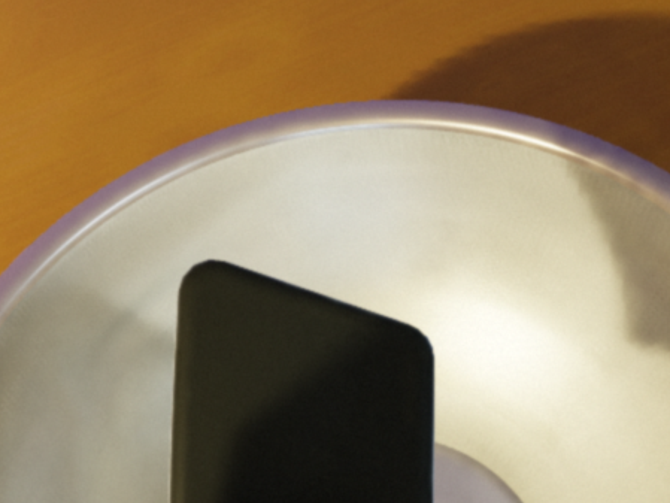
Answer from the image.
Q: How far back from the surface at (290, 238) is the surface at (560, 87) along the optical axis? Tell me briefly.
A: Roughly 8.4 centimeters farther from the camera.
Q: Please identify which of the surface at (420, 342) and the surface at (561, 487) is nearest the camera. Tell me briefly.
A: The surface at (420, 342), it seems.
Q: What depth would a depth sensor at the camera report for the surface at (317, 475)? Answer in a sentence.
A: That's 14.2 centimeters.
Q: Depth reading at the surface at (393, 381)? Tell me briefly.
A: About 14.6 centimeters from the camera.
